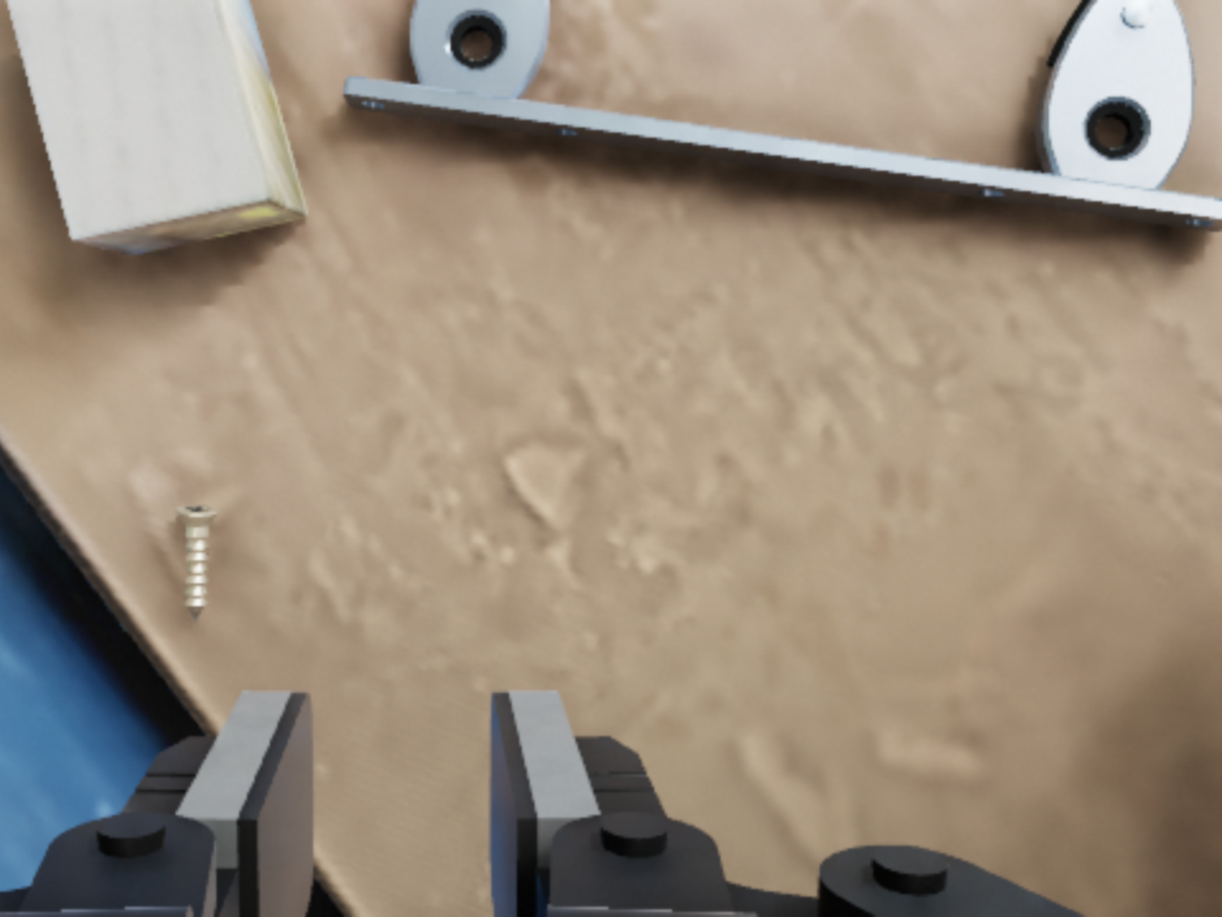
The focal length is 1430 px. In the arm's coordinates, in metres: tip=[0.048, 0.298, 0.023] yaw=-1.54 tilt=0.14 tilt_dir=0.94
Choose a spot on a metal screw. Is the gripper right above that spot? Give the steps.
Metal screw: pixel (199, 533)
Where the gripper would land: (475, 645)
Offset right in the picture: about -0.044 m
Offset up in the picture: about 0.018 m
Picture right, in the arm's axes = (cos(yaw), sin(yaw)) = (cos(-1.54), sin(-1.54)) = (0.031, -1.000)
Picture up, in the arm's axes = (-sin(yaw), cos(yaw)) = (1.000, 0.031)
Move = offset right * picture right + offset up * picture up = -0.044 * (0.031, -1.000) + 0.018 * (1.000, 0.031) = (0.017, 0.045) m
Target = tip + move = (0.048, 0.298) + (0.017, 0.045) = (0.065, 0.343) m
Distance to move = sqrt(0.017^2 + 0.045^2) = 0.048 m
Lined up (within 0.02 m)? 0.048 >= 0.02, so no
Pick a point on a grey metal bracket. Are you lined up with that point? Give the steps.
Grey metal bracket: pixel (1113, 62)
Where the gripper would land: (475, 645)
Offset right in the picture: about 0.095 m
Offset up in the picture: about 0.089 m
Picture right, in the arm's axes = (cos(yaw), sin(yaw)) = (cos(-1.54), sin(-1.54)) = (0.031, -1.000)
Picture up, in the arm's axes = (-sin(yaw), cos(yaw)) = (1.000, 0.031)
Move = offset right * picture right + offset up * picture up = 0.095 * (0.031, -1.000) + 0.089 * (1.000, 0.031) = (0.092, -0.092) m
Target = tip + move = (0.048, 0.298) + (0.092, -0.092) = (0.140, 0.206) m
Distance to move = sqrt(0.092^2 + (-0.092)^2) = 0.130 m
Lined up (within 0.02 m)? 0.130 >= 0.02, so no
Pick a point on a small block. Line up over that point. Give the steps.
Small block: pixel (187, 126)
Where the gripper would land: (475, 645)
Offset right in the picture: about -0.041 m
Offset up in the picture: about 0.080 m
Picture right, in the arm's axes = (cos(yaw), sin(yaw)) = (cos(-1.54), sin(-1.54)) = (0.031, -1.000)
Picture up, in the arm's axes = (-sin(yaw), cos(yaw)) = (1.000, 0.031)
Move = offset right * picture right + offset up * picture up = -0.041 * (0.031, -1.000) + 0.080 * (1.000, 0.031) = (0.079, 0.043) m
Target = tip + move = (0.048, 0.298) + (0.079, 0.043) = (0.127, 0.341) m
Distance to move = sqrt(0.079^2 + 0.043^2) = 0.090 m
Lined up to begin with (within 0.02 m)? 0.090 >= 0.02, so no
